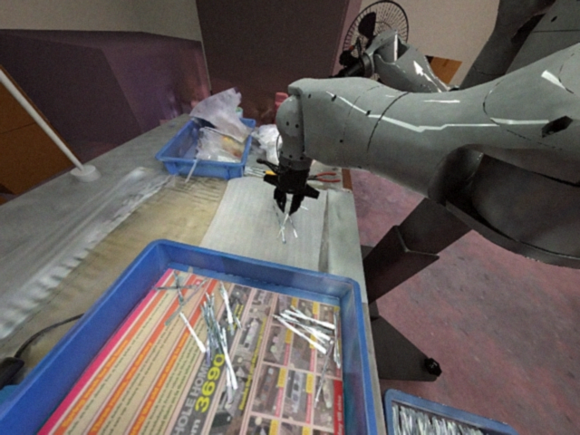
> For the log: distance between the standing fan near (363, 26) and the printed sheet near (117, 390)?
Between the standing fan near (363, 26) and the printed sheet near (117, 390), the distance is 2269 millimeters.
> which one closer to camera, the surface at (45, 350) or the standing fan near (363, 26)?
Of the surface at (45, 350) and the standing fan near (363, 26), the one in front from the camera's view is the surface at (45, 350).
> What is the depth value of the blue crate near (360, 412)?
The distance between the lens and the blue crate near (360, 412) is 228 millimeters.
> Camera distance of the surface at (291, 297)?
In this image, the depth of the surface at (291, 297) is roughly 376 millimeters.
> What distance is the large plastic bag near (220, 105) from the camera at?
The large plastic bag near (220, 105) has a depth from the camera of 755 millimeters.
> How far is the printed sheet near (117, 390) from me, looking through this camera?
Measured from the camera, the printed sheet near (117, 390) is 251 millimeters away.
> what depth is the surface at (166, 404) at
The camera sees the surface at (166, 404) at a depth of 250 millimeters.
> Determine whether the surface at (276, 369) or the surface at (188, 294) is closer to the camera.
Of the surface at (276, 369) and the surface at (188, 294), the one in front from the camera's view is the surface at (276, 369).
